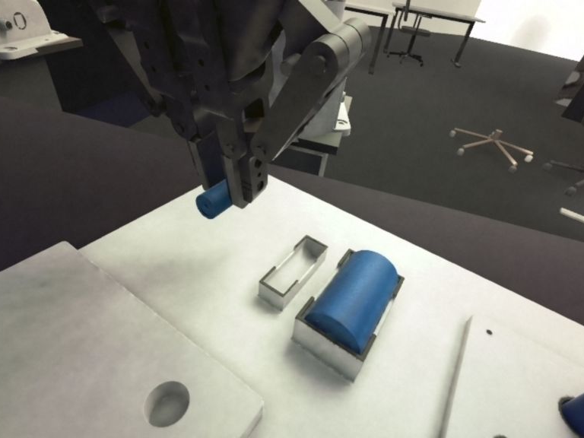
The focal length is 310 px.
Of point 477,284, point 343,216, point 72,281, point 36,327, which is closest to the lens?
point 36,327

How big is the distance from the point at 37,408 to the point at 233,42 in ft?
0.505

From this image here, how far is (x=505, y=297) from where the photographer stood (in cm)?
21.6

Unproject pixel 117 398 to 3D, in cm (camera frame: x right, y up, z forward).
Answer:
(-7.1, -7.2, 12.7)

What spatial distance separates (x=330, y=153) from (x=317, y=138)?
24 millimetres

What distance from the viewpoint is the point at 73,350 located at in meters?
0.139

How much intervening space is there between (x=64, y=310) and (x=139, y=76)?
11.8cm

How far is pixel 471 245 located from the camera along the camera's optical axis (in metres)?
0.268

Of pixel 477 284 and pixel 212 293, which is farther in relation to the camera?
pixel 477 284

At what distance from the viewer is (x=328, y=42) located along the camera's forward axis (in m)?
0.087

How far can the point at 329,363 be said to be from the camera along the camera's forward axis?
162 mm

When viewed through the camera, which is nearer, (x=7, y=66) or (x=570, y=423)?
(x=570, y=423)

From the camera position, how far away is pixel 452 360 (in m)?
0.174

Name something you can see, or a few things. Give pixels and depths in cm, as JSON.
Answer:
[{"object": "thin blue rod", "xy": [220, 197], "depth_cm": 16.8}, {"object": "large blue cylinder", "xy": [344, 303], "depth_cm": 15.5}]

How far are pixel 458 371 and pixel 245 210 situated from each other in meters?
0.177

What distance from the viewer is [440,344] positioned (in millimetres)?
181

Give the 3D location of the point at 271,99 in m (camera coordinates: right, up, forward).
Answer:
(-0.022, 0.133, 0.347)

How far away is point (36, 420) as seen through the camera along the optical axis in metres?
0.118
